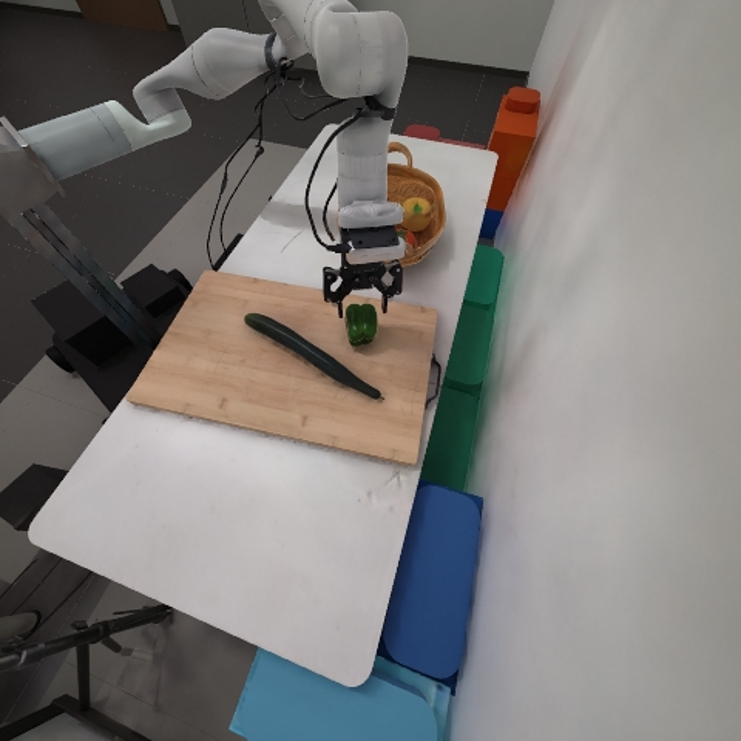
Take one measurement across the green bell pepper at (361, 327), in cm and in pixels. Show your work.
Real size ≈ 8.0 cm
Edges: (361, 305), (361, 345)
Apparent size = 345 - 305 = 40 px
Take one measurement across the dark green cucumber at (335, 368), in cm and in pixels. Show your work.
Real size ≈ 33.8 cm
Edges: (247, 313), (384, 399)
Apparent size = sqrt((384 - 247)^2 + (399 - 313)^2) = 162 px
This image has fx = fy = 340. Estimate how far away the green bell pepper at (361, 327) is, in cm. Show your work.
Distance = focal length * real size / apparent size = 340 * 8.0 / 40 = 68.0 cm
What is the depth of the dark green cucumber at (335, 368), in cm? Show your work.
Distance = focal length * real size / apparent size = 340 * 33.8 / 162 = 70.9 cm
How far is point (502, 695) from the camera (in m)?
0.389
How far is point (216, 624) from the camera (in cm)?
49.5
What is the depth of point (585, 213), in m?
0.567
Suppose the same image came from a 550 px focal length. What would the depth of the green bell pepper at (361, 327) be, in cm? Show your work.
Distance = focal length * real size / apparent size = 550 * 8.0 / 40 = 110.0 cm
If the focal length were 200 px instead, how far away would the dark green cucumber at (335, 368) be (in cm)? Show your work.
Distance = focal length * real size / apparent size = 200 * 33.8 / 162 = 41.7 cm
